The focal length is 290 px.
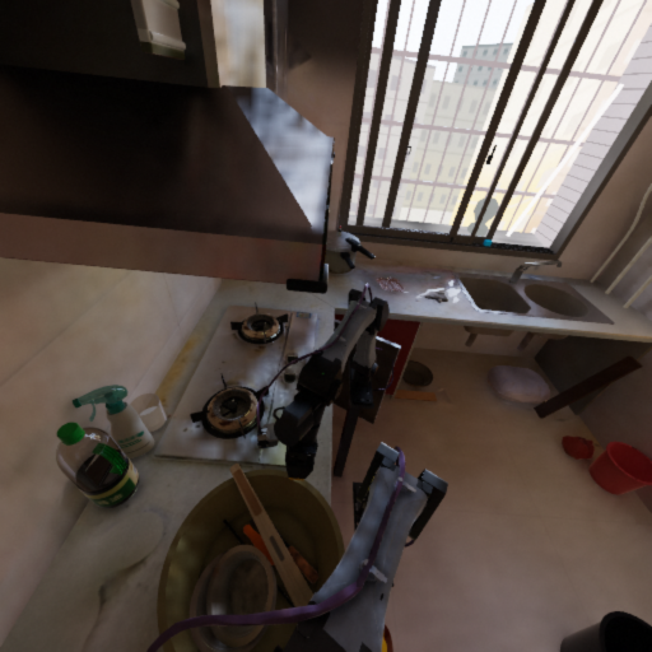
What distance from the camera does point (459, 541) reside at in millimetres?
1342

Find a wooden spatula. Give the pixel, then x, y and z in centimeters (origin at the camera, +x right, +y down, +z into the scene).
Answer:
(256, 511), at (-15.6, 41.6, 65.0)

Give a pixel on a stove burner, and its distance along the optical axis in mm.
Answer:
[214, 410], 879 mm

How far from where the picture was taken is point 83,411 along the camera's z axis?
66.3 centimetres

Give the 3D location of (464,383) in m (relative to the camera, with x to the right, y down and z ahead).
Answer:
(1.006, 0.422, 2.106)

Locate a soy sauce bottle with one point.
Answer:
(97, 473)

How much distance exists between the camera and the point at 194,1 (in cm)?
37.7

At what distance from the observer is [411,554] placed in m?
1.289

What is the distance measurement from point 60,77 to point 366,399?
98.8 cm

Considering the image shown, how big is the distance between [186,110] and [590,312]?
205.3 centimetres

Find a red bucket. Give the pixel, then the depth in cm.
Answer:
(620, 471), 148.7 cm

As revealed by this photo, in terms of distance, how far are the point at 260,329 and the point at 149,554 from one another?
2.537 feet

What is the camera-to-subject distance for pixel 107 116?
1.271 ft

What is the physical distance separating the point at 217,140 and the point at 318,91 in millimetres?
1307

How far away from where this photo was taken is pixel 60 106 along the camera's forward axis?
0.390 metres

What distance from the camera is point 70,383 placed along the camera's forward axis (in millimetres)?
621

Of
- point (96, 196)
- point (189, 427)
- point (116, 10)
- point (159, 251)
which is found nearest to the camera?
point (159, 251)

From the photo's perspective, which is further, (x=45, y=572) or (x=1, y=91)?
(x=45, y=572)

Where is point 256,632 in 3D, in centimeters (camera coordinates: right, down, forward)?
(-12.3, 54.5, 51.5)

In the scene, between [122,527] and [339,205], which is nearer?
[122,527]

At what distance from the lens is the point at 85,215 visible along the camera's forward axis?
29.6cm
